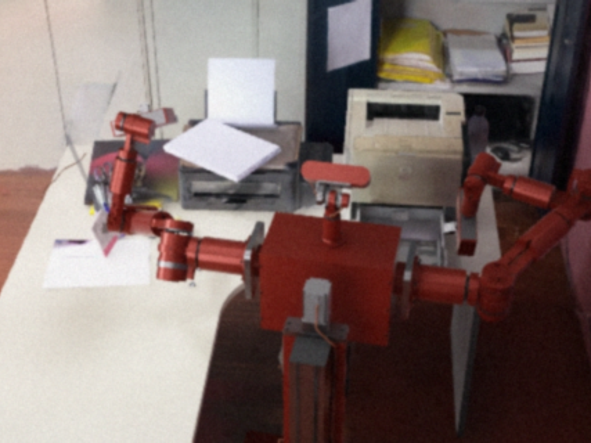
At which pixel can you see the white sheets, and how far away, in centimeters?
(67,256), 303.8 centimeters

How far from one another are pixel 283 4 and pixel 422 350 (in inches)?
58.47

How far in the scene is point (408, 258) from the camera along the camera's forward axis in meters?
2.320

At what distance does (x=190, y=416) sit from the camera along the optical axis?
2.525 metres

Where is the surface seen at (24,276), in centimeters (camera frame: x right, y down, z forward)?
(-79.0, 15.9, 296.8)

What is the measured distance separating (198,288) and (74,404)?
53.4 cm

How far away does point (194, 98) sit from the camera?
4416mm

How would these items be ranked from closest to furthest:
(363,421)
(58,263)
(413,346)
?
1. (58,263)
2. (363,421)
3. (413,346)

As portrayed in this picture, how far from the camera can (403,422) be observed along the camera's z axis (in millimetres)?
3507

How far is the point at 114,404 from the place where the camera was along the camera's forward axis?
2.554 meters

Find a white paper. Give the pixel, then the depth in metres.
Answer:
(244, 85), 3.357 metres

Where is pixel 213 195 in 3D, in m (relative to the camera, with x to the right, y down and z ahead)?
(-0.256, -0.080, 3.200)

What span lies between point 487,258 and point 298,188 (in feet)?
2.033

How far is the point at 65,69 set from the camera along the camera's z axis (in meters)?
4.390

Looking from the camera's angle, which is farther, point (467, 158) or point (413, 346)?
point (413, 346)

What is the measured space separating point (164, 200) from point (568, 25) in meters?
1.751

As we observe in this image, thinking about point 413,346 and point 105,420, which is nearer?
point 105,420

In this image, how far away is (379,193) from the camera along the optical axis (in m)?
3.103

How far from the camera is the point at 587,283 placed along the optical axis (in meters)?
3.800
